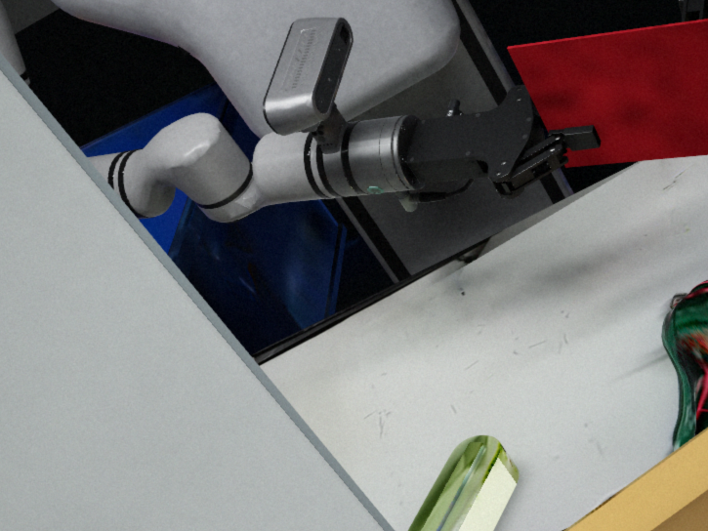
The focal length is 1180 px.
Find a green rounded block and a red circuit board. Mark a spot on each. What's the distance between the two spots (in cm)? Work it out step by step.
Green rounded block: pixel (462, 520), depth ~ 80.5 cm
Red circuit board: pixel (639, 89), depth ~ 77.6 cm
Difference across the image ~ 31.4 cm
Depth difference = 80.5 - 77.6 = 2.9 cm
Straight-line distance = sqrt(difference across the image**2 + depth difference**2) = sqrt(31.4**2 + 2.9**2) = 31.5 cm
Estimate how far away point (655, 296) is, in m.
0.935
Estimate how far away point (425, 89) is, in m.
1.211
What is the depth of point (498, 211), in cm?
130.2
